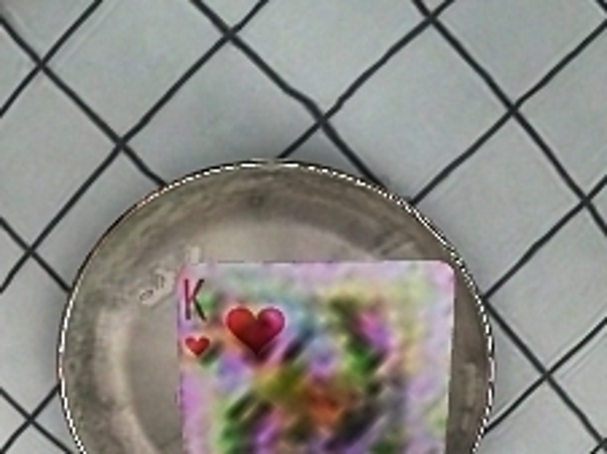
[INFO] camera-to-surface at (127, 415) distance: 8.1 in
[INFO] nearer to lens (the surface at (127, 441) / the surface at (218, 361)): the surface at (218, 361)
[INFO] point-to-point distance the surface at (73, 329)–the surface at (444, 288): 4.8 in
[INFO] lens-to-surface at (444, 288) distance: 5.0 in
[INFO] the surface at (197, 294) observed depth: 5.0 in
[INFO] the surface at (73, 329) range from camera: 7.6 in
